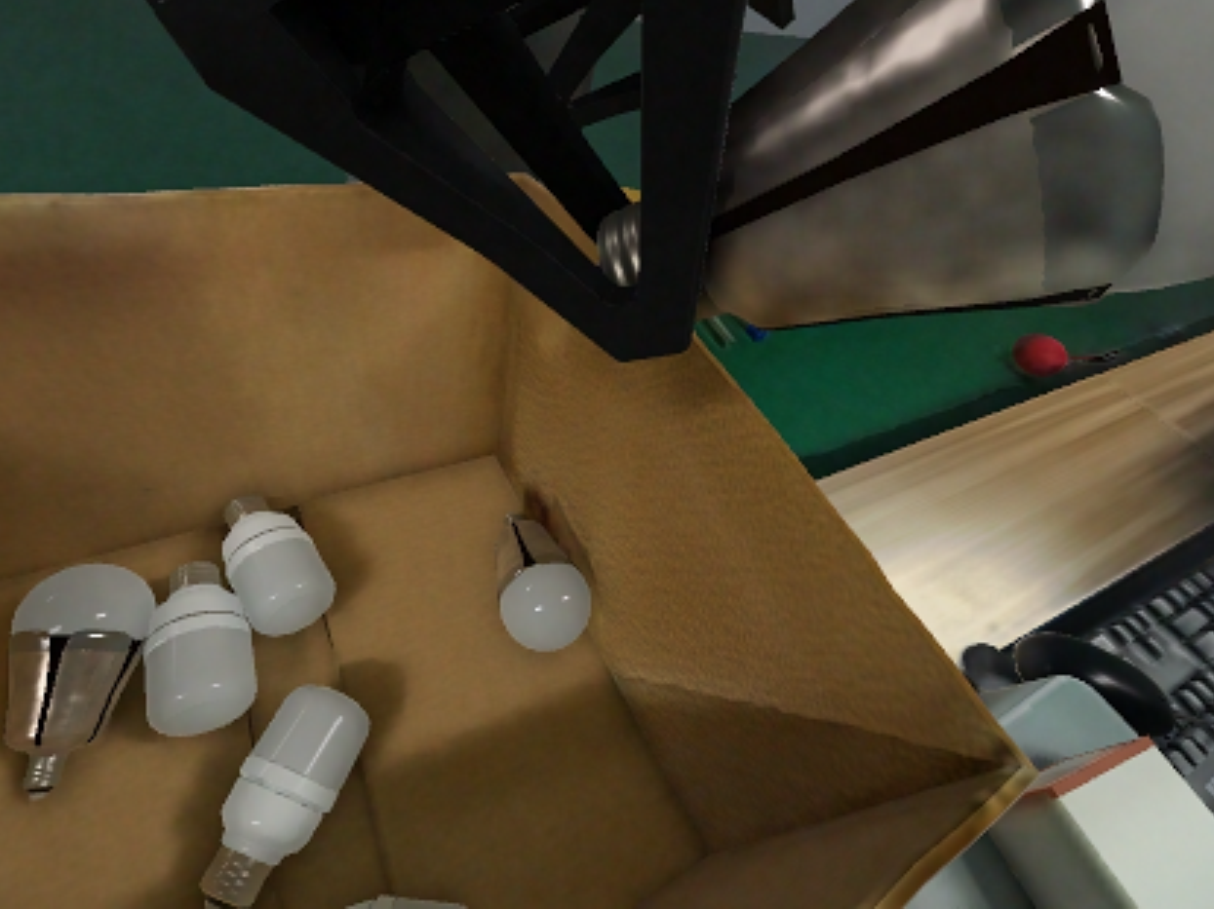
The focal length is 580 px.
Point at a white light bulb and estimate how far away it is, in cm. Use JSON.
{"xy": [279, 770], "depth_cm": 27.5}
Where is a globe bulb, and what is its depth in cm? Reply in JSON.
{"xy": [557, 594], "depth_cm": 34.9}
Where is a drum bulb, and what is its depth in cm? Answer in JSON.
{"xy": [197, 676], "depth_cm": 29.1}
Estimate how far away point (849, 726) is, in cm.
19.9
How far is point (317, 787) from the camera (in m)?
0.279
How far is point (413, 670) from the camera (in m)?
0.359
